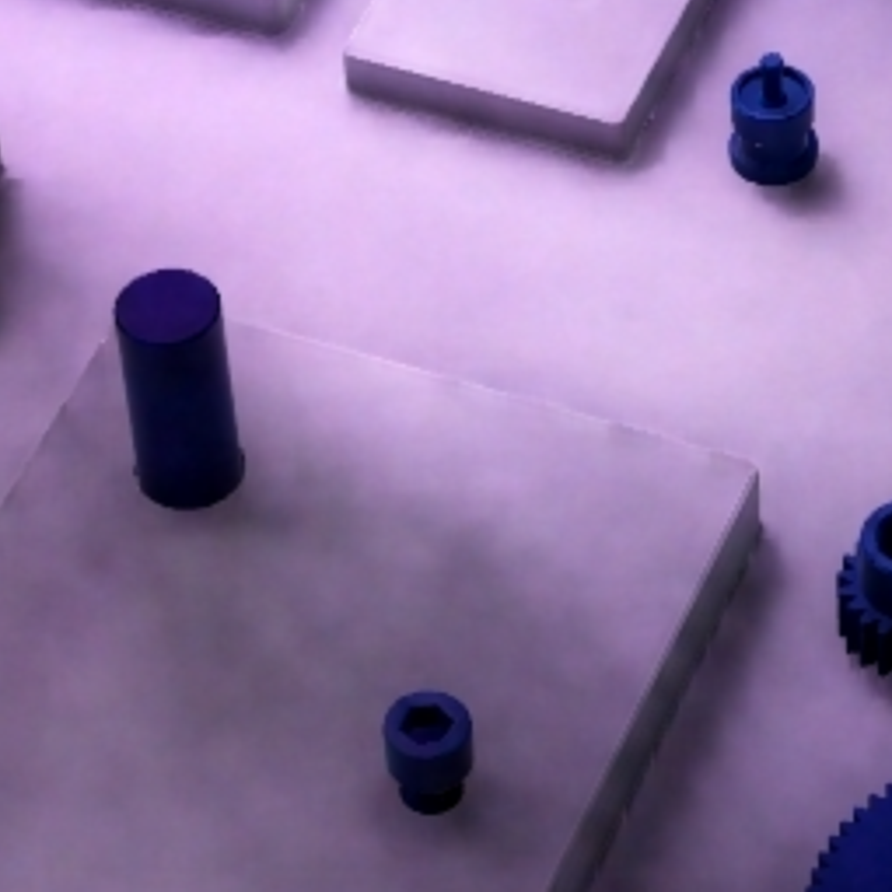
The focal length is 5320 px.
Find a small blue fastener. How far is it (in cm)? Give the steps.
Position in the image: (442, 760)
Edges: (385, 758), (473, 748)
Size in pixels = √((473 − 385)² + (758 − 748)²) = 89 px
Actual size ≈ 1.3 cm
Distance from the camera = focal length × actual size ÷ size in pixels = 5320 × 1.3 ÷ 89 = 77.7 cm
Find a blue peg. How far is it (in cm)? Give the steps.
Position in the image: (152, 323)
Edges: (126, 397), (230, 382)
Size in pixels = √((230 − 126)² + (397 − 382)²) = 105 px
Actual size ≈ 1.6 cm
Distance from the camera = focal length × actual size ÷ size in pixels = 5320 × 1.6 ÷ 105 = 81.1 cm
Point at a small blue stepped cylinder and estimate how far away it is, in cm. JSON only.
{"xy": [778, 127], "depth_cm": 85.2}
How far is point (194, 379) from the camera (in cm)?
78.4
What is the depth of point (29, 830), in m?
0.763
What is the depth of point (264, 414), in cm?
81.5
